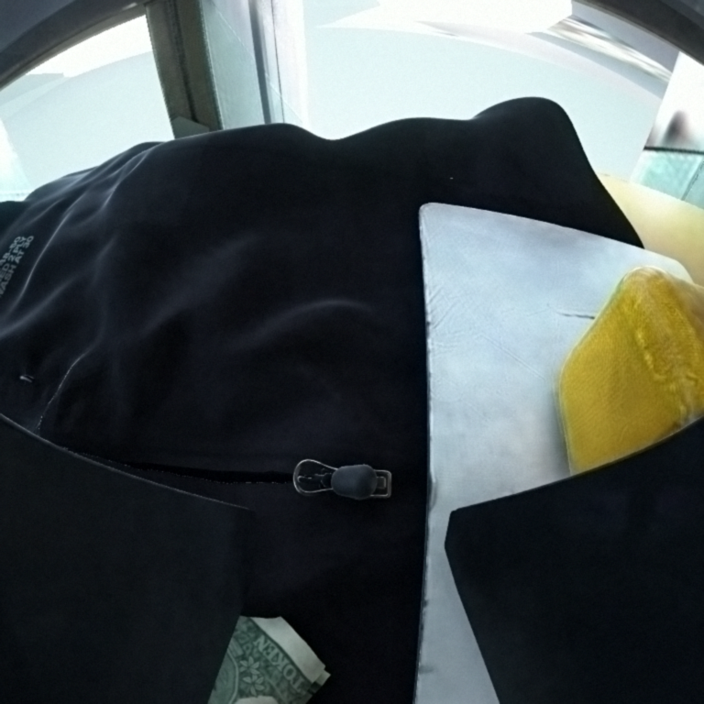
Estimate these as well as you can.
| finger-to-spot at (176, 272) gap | 133 mm. |
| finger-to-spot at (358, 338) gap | 73 mm. |
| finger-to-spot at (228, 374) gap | 71 mm. |
